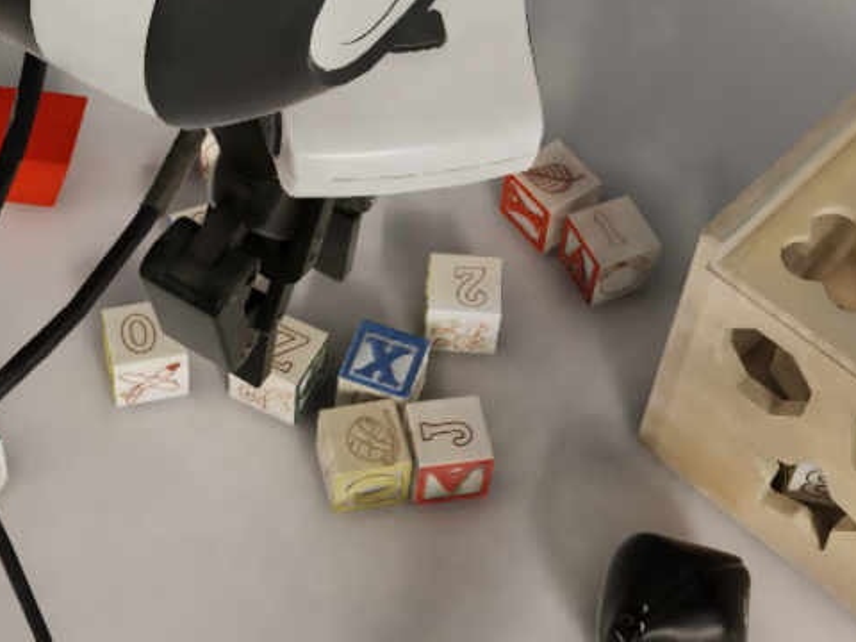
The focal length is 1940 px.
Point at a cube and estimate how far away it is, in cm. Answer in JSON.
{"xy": [145, 346], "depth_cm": 77.3}
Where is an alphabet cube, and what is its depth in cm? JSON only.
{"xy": [350, 439], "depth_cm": 75.1}
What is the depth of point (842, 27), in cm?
93.7
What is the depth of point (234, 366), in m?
0.588
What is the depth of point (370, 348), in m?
0.778
